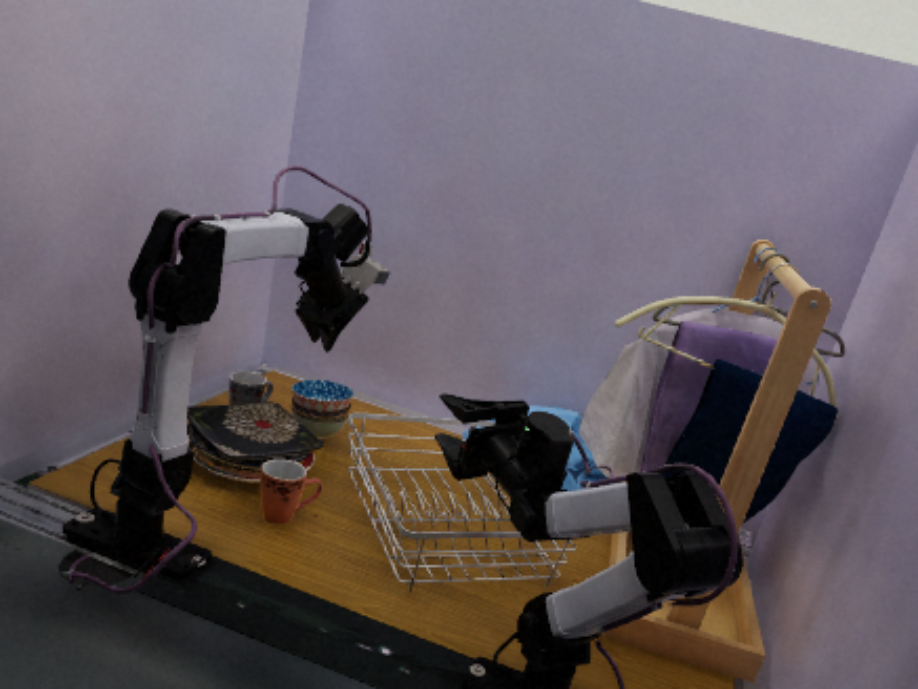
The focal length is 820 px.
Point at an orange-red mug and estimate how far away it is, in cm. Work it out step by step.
Pixel: (278, 505)
Edges: (291, 462), (291, 516)
Apparent span = 516 - 462 = 54 px
Actual span ~ 8.8 cm
Distance from the camera = focal length * actual span / apparent span = 820 * 8.8 / 54 = 133.6 cm
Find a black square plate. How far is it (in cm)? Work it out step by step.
Pixel: (213, 423)
Edges: (199, 434), (306, 428)
Apparent span = sqrt((306 - 199)**2 + (434 - 428)**2) = 107 px
Actual span ~ 19.0 cm
Distance from the camera = focal length * actual span / apparent span = 820 * 19.0 / 107 = 145.6 cm
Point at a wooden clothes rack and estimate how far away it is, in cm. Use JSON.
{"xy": [776, 404], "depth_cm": 109.4}
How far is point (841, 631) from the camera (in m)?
0.980
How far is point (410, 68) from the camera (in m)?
1.648
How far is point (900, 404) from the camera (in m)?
1.044
